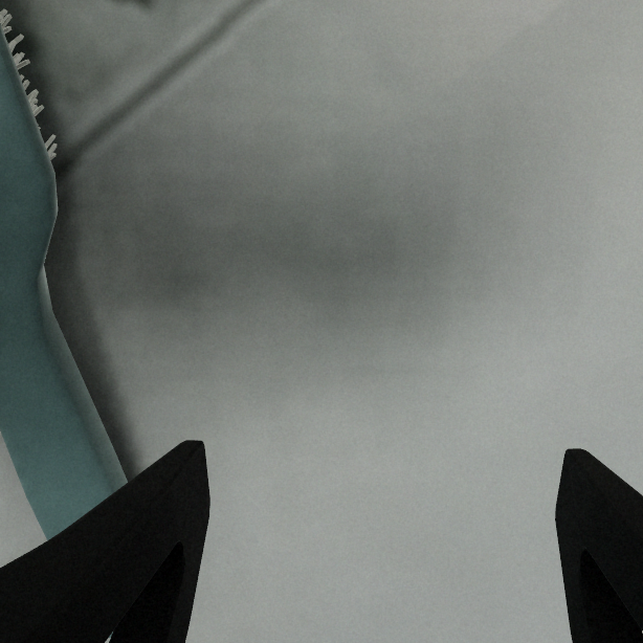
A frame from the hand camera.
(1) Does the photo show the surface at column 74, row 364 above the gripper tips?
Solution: yes
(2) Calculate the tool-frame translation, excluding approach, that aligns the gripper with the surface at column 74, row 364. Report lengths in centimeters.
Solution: 7.0 to the left, 1.3 down
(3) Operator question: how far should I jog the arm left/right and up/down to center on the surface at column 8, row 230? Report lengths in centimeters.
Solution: 7.1 to the left, 2.4 up
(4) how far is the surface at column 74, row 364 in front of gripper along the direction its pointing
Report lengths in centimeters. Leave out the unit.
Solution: 5.0
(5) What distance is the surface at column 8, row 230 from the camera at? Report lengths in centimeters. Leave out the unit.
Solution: 14.1
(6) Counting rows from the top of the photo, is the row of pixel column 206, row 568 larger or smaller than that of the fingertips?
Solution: larger
